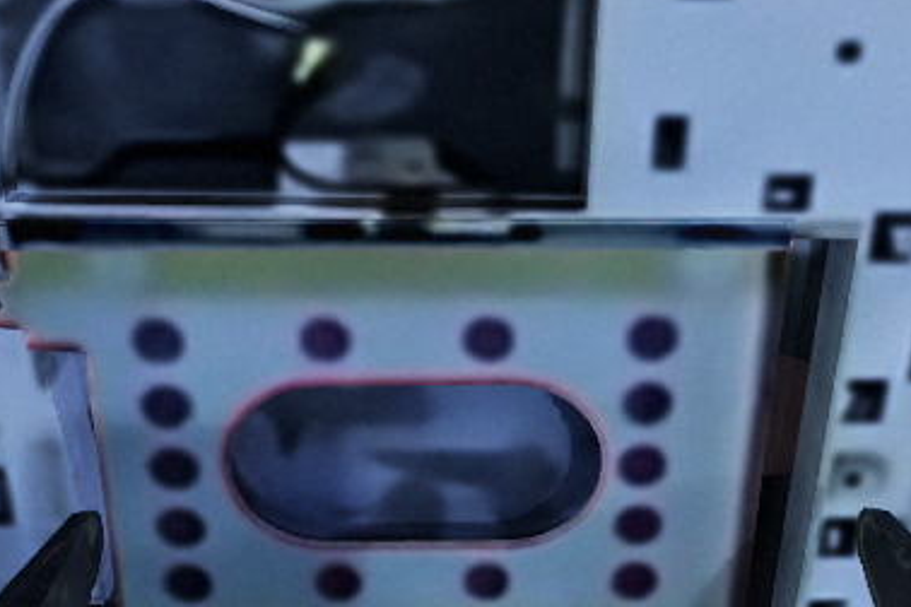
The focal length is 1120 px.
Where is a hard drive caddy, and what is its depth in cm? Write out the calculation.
Pixel: (683, 538)
Opposite edges: (91, 411), (804, 411)
Size in pixels = 804 − 91 = 713 px
Physical size ≈ 10.1 cm
Depth = focal length × physical size ÷ size in pixels = 1120 × 10.1 ÷ 713 = 15.9 cm
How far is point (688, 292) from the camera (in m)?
0.146
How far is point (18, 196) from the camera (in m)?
0.143
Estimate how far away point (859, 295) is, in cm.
14.7
